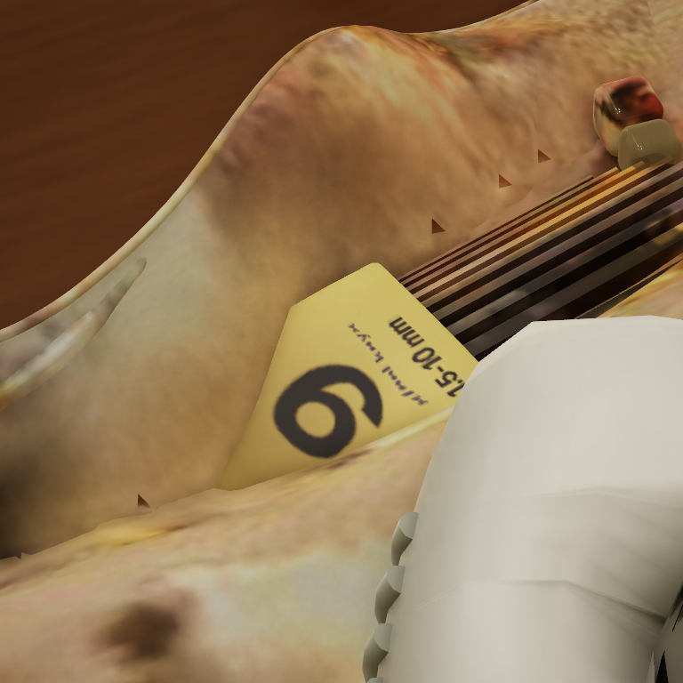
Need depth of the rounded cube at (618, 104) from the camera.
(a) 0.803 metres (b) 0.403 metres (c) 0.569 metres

(c)

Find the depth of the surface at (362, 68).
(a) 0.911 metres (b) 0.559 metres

(b)

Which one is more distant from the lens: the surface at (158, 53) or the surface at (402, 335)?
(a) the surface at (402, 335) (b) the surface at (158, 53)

(b)

